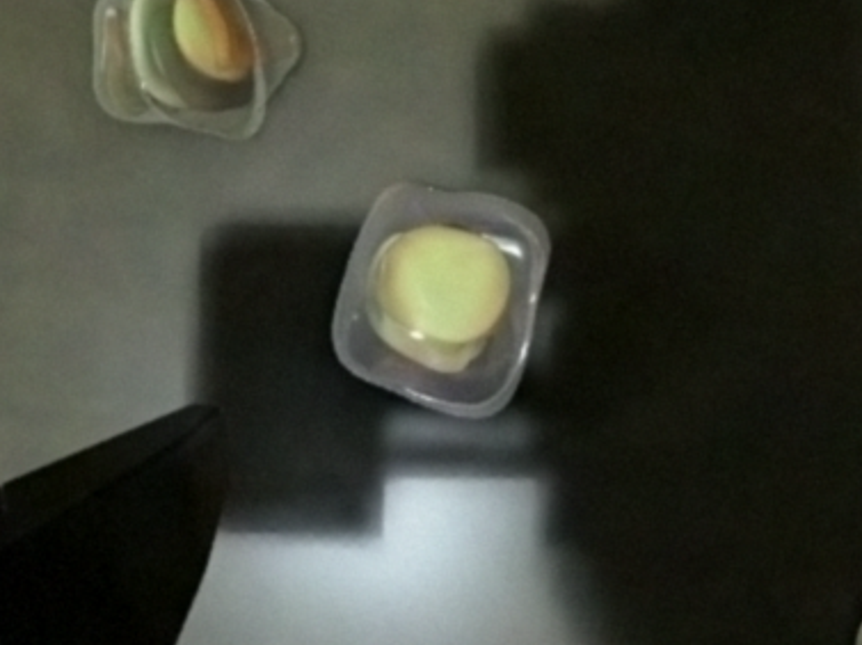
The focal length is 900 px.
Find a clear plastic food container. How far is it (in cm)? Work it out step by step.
Pixel: (456, 284)
Edges: (409, 400), (473, 192)
Apparent size = sqrt((473 - 409)**2 + (400 - 192)**2) = 218 px
Real size ~ 4.4 cm
Distance = focal length * real size / apparent size = 900 * 4.4 / 218 = 18.2 cm
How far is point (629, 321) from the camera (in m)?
0.195
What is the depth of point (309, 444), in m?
0.194
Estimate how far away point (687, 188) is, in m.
0.197
